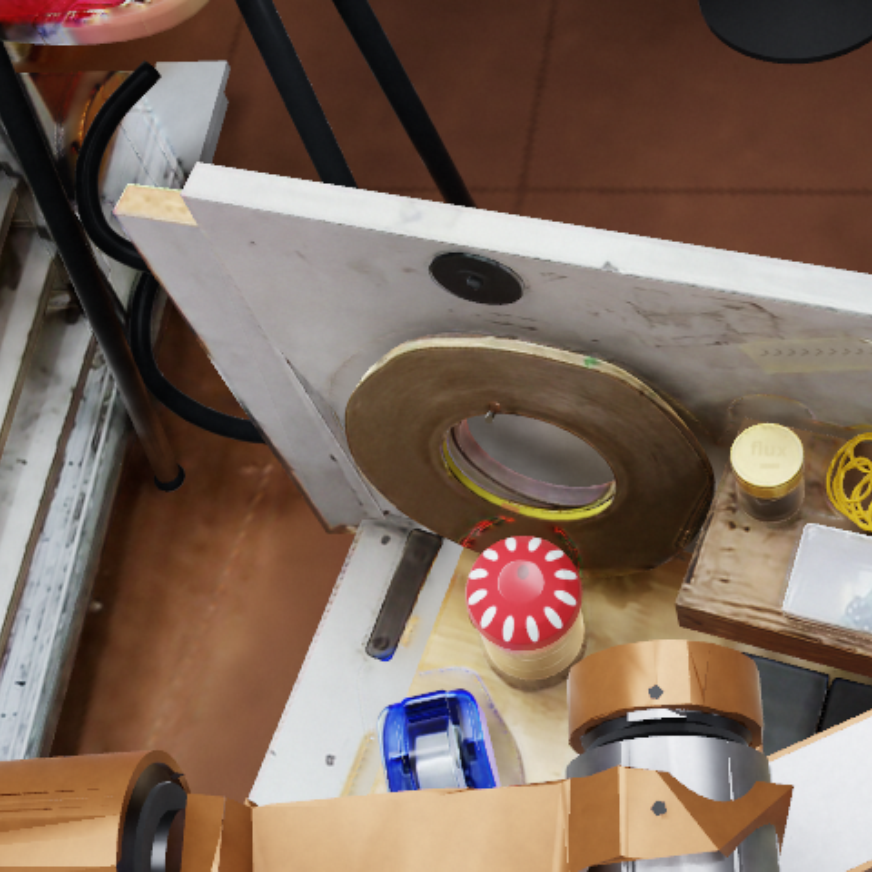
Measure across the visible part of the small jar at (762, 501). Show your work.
Real size ≈ 2.4 cm
Edge pixels: (739, 503), (802, 499)
Apparent size = √((802 − 739)² + (503 − 499)²) = 63 px
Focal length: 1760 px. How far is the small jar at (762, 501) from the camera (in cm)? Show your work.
Distance = focal length × real size ÷ apparent size = 1760 × 2.4 ÷ 63 = 67.0 cm
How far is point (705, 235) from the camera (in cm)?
189.7
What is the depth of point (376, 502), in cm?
95.5
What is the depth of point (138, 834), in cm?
41.5
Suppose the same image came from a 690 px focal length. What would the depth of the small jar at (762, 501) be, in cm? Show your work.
Distance = focal length × real size ÷ apparent size = 690 × 2.4 ÷ 63 = 26.3 cm
